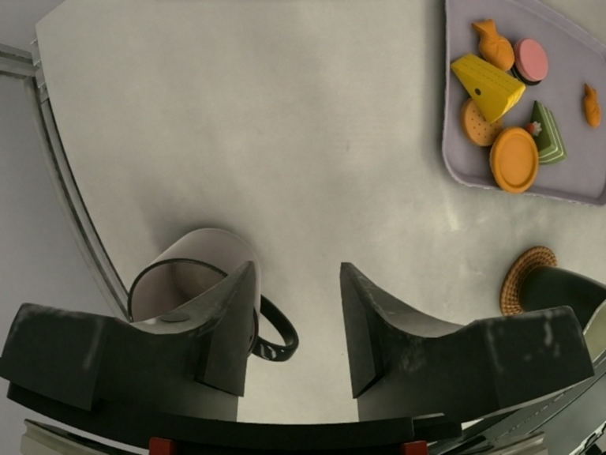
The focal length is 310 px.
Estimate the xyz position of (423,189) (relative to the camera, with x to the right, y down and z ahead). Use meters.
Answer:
(0.108, -0.034, 0.262)

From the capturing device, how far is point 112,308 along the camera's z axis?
30.6 centimetres

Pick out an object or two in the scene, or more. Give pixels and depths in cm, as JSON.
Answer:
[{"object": "small tan pastry", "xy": [477, 124], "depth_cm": 23.6}, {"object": "pink macaron", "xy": [531, 50], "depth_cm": 20.7}, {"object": "orange pastry", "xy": [497, 44], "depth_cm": 21.2}, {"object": "orange round disc", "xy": [512, 171], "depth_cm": 23.9}, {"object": "green striped pastry", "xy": [546, 122], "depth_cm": 22.9}]

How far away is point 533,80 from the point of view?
0.220 m

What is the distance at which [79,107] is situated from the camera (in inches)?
8.56

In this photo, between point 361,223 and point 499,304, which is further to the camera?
point 499,304

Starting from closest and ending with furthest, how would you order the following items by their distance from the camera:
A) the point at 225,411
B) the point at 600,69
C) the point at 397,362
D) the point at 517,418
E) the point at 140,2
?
the point at 397,362
the point at 225,411
the point at 140,2
the point at 600,69
the point at 517,418

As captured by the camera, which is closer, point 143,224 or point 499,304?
point 143,224

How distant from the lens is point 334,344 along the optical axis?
0.296 metres

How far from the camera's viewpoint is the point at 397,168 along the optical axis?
0.255 metres

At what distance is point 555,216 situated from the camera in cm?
28.2

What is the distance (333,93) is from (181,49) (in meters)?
0.135

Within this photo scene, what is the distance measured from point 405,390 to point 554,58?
389mm

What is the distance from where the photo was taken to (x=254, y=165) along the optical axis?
9.68 inches

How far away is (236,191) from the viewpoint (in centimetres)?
25.0

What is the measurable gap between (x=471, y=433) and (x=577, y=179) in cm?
41.5

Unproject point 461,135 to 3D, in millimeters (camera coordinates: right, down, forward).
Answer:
(146, -84, 248)
